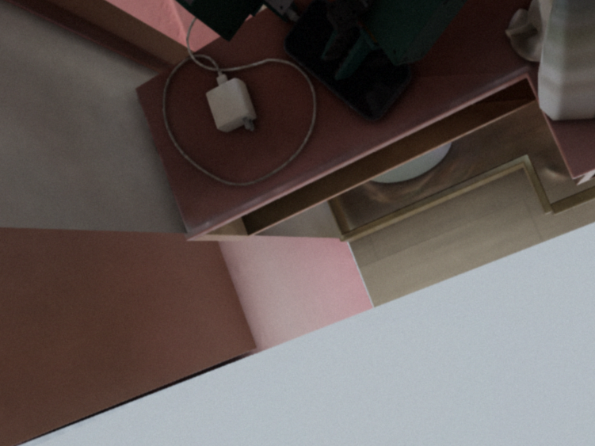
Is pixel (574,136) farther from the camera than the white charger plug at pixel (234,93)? no
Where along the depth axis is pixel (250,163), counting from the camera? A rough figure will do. From where the picture was taken, pixel (250,163) is about 75 centimeters away.
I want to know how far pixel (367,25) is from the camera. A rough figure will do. Pixel (367,25) appears at a camera distance of 59 centimeters.
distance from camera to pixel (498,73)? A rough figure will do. The depth of pixel (498,73) is 64 centimeters.
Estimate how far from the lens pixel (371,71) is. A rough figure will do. The z-distance from the camera to pixel (371,71) is 68 centimeters.
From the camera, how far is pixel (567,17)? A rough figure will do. From the viewpoint of this photo, pixel (567,17) is 39 centimeters away.
